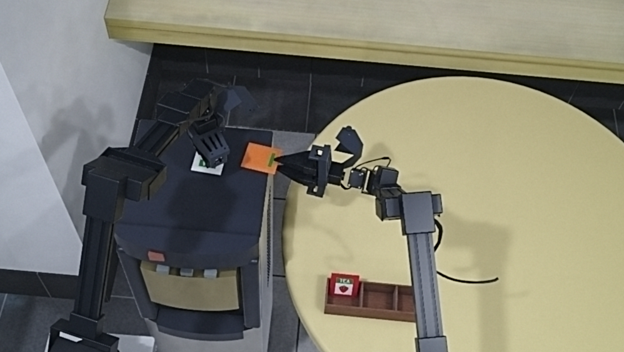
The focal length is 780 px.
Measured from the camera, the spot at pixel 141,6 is 2.25 m away.
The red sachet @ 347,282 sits 1.76 m from the camera.
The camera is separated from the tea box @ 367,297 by 1.79 m.
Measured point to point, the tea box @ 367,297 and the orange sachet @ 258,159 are 0.42 m apart.
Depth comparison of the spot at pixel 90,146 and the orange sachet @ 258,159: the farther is the spot at pixel 90,146.
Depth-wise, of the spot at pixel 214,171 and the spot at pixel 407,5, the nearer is the spot at pixel 214,171.
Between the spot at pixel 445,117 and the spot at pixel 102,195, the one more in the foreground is the spot at pixel 102,195.
